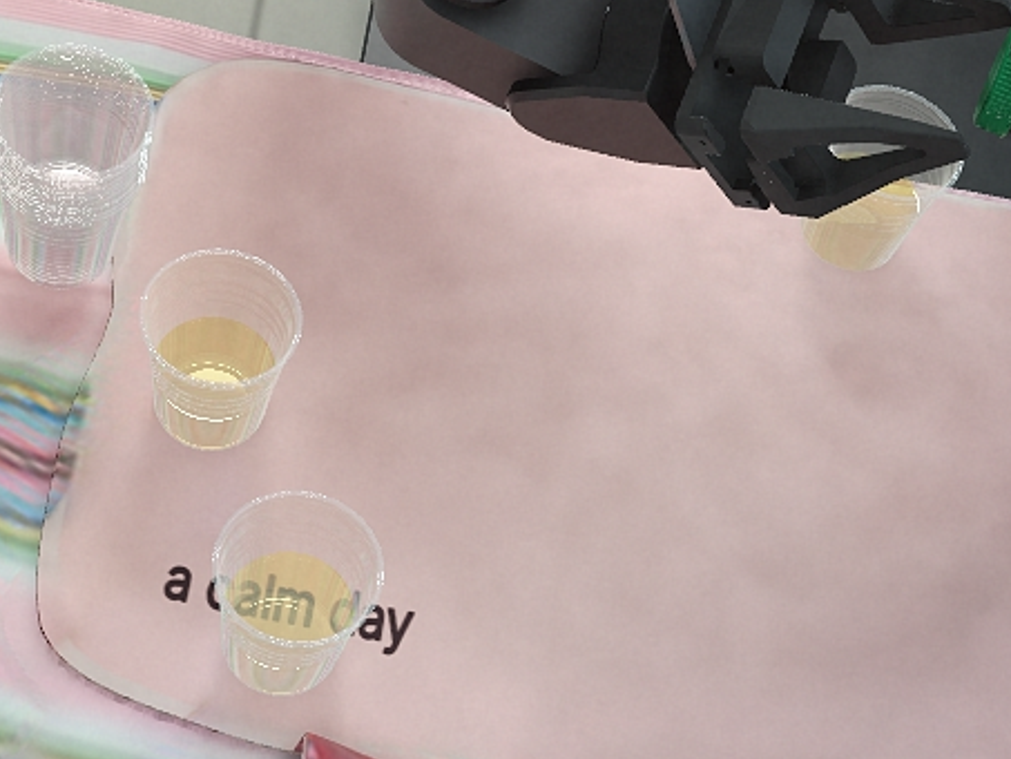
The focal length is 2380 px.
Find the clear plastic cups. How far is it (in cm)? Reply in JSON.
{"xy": [65, 112], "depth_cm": 102.2}
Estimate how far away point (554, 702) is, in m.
0.991
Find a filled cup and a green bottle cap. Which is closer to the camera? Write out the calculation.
Filled cup: pixel (230, 342), depth ≈ 101.9 cm
Green bottle cap: pixel (996, 92), depth ≈ 84.9 cm
Comparison: 84.9 < 101.9
Closer to the camera: green bottle cap
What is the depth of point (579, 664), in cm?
100.2
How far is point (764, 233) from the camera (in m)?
1.141
